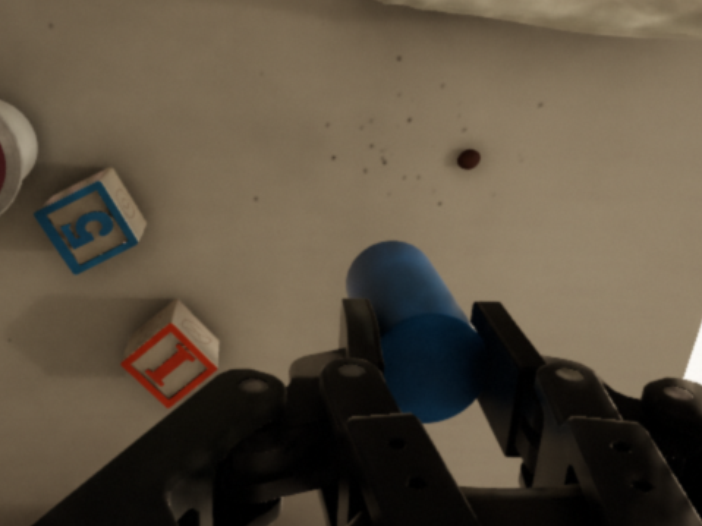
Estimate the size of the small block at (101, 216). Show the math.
True size ≈ 3.8 cm
Edges: (51, 242), (133, 201)
Size in the image = √((133 − 51)² + (242 − 201)²) = 92 px
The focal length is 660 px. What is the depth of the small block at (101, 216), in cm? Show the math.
Distance = focal length × true size / size in the image = 660 × 3.8 / 92 = 27.3 cm
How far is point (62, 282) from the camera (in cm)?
29.6
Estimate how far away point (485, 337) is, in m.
0.157
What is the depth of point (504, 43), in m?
0.288
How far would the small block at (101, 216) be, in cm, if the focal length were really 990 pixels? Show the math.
Distance = focal length × true size / size in the image = 990 × 3.8 / 92 = 40.9 cm
